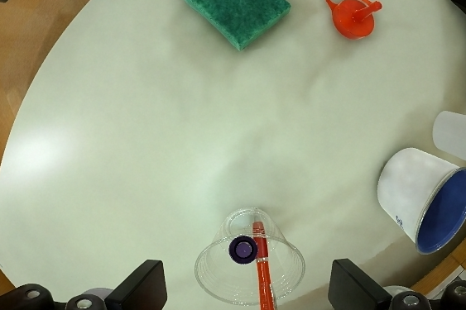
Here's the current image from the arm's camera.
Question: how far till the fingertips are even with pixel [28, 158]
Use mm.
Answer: 114 millimeters

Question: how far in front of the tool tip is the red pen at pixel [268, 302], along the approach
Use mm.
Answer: 77 millimeters

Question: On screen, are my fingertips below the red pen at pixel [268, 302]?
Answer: No

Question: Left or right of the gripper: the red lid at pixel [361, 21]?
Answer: Right

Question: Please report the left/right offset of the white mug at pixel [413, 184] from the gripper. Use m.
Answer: 0.157 meters right

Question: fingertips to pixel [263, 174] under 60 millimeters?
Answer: No

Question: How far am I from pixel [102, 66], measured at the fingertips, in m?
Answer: 0.231 meters

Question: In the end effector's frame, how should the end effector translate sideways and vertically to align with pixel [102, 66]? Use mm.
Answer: 151 millimeters left and 156 millimeters up

